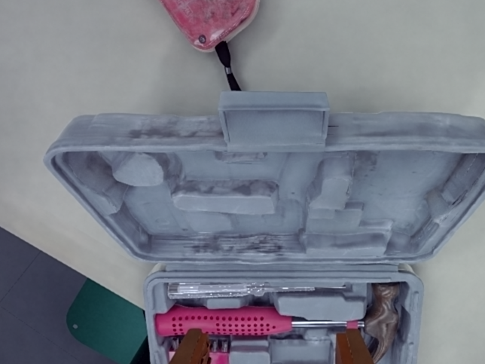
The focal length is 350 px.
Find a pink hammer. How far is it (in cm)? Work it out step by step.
Location: (379, 318)
Endpoints: (160, 335), (398, 322)
Span in the image = √((398 - 160)² + (335 - 322)²) = 238 px
Physical span ≈ 17.5 cm
Distance from the camera = focal length · physical span / span in the image = 350 · 17.5 / 238 = 25.7 cm
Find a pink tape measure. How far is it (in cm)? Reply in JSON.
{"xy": [223, 9], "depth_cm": 20.4}
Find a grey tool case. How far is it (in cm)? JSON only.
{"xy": [388, 173], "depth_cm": 18.2}
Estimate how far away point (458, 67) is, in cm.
22.9
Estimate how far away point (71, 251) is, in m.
0.264
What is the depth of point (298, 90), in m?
0.234
